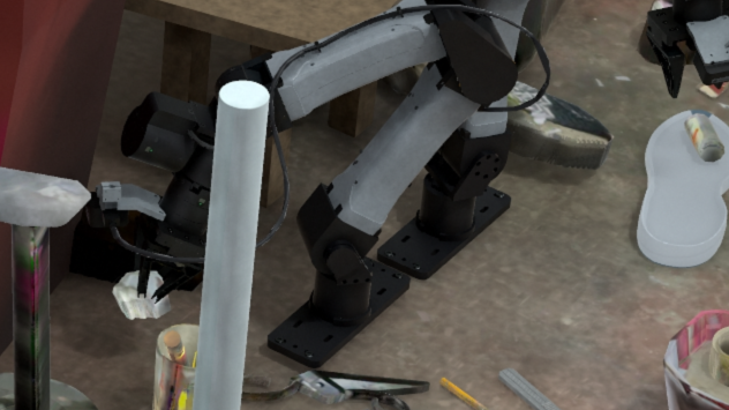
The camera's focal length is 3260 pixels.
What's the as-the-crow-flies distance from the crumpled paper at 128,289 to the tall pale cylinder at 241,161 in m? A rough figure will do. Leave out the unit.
0.9
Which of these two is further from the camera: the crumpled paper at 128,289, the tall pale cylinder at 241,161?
crumpled paper
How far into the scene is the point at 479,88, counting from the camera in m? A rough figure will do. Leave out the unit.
3.4
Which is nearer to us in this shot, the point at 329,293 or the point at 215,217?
point at 215,217
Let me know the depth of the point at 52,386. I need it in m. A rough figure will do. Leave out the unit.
3.4
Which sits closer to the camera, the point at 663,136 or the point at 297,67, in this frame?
point at 297,67
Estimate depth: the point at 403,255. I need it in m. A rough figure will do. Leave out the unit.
3.7
